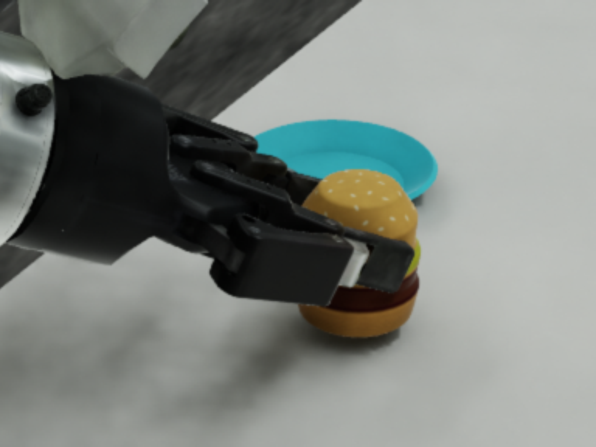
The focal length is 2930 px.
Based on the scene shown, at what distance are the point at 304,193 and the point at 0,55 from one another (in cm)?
18.2

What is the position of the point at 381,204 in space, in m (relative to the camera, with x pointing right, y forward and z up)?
(0.034, 1.213, 0.008)

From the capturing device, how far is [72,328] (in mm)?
1253

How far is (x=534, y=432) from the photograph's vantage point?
118.3cm

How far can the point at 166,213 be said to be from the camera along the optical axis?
1.147 meters

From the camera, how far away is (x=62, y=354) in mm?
1234

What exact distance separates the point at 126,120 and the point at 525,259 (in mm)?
246

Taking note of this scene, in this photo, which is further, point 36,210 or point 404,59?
point 404,59

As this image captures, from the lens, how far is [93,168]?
1.127 meters

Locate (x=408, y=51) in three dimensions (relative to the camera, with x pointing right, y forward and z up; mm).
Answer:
(57, 1502, 88)

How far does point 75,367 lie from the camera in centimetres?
122.5

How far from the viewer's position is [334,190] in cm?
122.0

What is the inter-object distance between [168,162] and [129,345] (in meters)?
0.099

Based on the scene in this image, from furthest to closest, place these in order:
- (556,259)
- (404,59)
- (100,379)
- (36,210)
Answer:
1. (404,59)
2. (556,259)
3. (100,379)
4. (36,210)

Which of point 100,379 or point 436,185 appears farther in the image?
point 436,185

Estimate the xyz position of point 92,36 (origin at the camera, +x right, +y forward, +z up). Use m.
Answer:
(-0.077, 1.092, 0.070)

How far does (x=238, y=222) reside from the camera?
1.140 m

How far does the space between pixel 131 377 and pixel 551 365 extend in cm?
17.6

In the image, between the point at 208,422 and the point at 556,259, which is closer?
the point at 208,422

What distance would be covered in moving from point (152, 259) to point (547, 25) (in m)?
0.320

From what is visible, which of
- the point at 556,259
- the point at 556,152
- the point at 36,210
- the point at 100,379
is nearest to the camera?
the point at 36,210

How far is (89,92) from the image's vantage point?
1135mm

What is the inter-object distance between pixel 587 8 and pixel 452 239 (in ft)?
0.883
